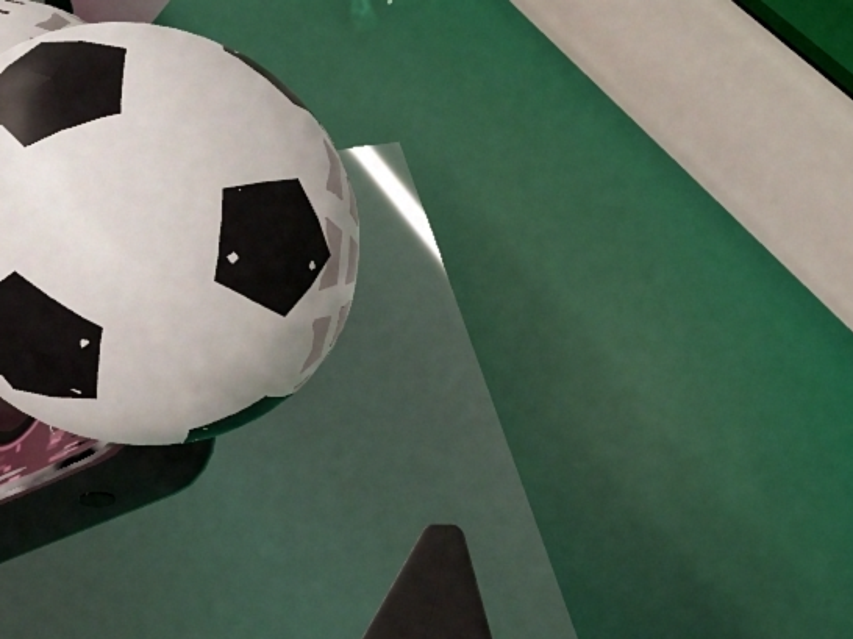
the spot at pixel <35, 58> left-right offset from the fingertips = 5.4 cm left
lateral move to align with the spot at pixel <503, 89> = 0.9 cm right
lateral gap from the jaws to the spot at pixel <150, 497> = 6.4 cm left
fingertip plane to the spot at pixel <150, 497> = 4.3 cm
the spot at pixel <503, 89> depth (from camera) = 25.7 cm
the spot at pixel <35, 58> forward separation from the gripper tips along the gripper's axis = 3.5 cm
